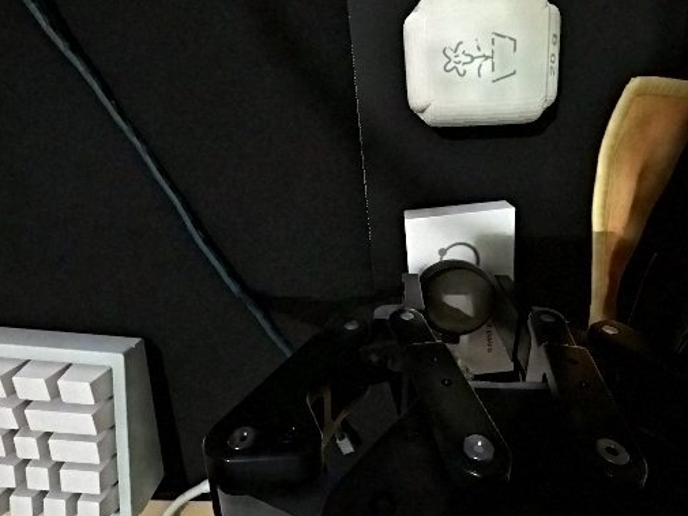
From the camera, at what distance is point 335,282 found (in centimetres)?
21.1

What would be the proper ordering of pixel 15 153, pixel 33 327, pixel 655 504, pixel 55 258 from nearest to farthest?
1. pixel 655 504
2. pixel 15 153
3. pixel 55 258
4. pixel 33 327

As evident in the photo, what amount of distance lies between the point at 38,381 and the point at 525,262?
26.6 cm

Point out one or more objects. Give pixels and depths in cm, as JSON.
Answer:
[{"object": "white case", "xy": [485, 55], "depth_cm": 12.2}, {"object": "white keyboard", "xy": [19, 434], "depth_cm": 24.1}, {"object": "round grey disc", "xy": [458, 309], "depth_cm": 15.6}, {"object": "small white box", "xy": [472, 228], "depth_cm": 15.2}]

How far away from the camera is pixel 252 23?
0.169 m

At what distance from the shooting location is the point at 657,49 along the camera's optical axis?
12.8 centimetres

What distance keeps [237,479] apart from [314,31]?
0.172 meters

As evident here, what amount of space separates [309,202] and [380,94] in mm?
68

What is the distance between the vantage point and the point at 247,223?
8.14 inches

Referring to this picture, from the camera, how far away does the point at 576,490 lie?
6.5 centimetres

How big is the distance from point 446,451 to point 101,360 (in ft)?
0.729

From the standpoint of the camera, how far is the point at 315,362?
102 mm

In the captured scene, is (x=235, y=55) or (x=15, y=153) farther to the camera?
(x=15, y=153)

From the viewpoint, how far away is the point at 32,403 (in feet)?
0.775

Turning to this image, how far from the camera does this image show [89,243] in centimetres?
22.7

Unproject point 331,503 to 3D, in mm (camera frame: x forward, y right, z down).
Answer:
(70, -1, 44)

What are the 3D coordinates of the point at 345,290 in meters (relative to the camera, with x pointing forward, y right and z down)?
(0.212, 0.005, 0.018)

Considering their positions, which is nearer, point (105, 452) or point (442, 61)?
point (442, 61)
